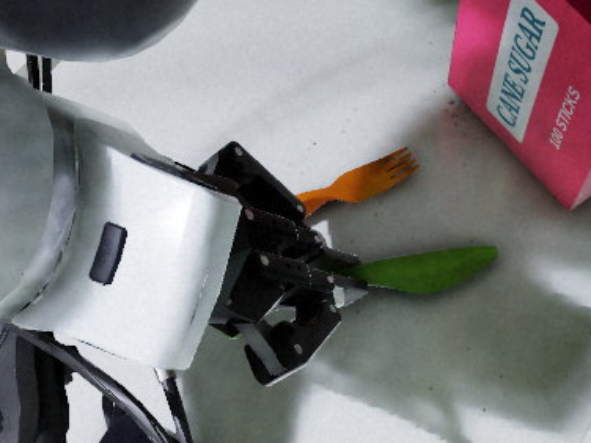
(1) From the camera's point of view, is the green utensil at (415,274) more than 10 inches away? True or false?
Solution: true
(2) distance point (574,281) and point (404,170)
Tell me briefly.
Solution: About 5.1 inches, straight-line.
(3) How much further from the camera does point (404,170) appear to be than point (277,426)? Tell me briefly.
Solution: 2.7 inches more distance.
(4) Nearer to camera: point (208,205), or point (480,162)? Answer in a sentence.
Solution: Point (208,205) is closer.
(5) Find the depth of point (186,384). Tell me briefly.
Solution: Close to 17.7 inches.
(6) Point (574,281) is how far from the camera? Tell me briefly.
Solution: Looks like 17.9 inches.
(7) I'm checking: point (464,153) further than 8 inches from the camera? True or false?
Solution: true
(8) Say how far the green utensil at (415,274) is from point (208,205). Tell me briefly.
Solution: About 9.0 inches apart.
